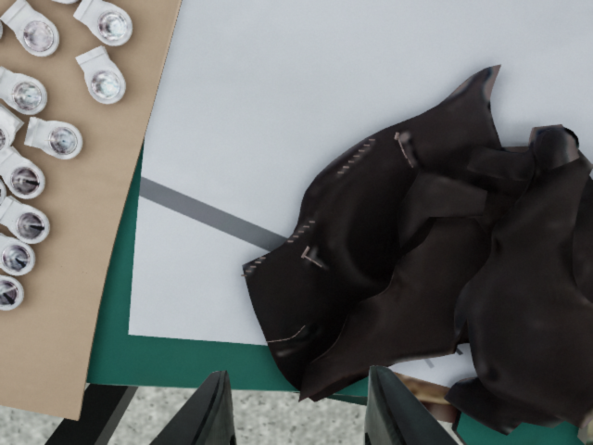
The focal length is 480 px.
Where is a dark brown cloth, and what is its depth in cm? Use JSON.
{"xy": [330, 298], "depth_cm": 28.4}
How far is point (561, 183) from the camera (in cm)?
26.2
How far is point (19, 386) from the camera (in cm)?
29.7
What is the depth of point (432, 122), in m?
0.28
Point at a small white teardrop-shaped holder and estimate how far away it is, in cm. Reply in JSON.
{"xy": [93, 63], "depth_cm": 26.6}
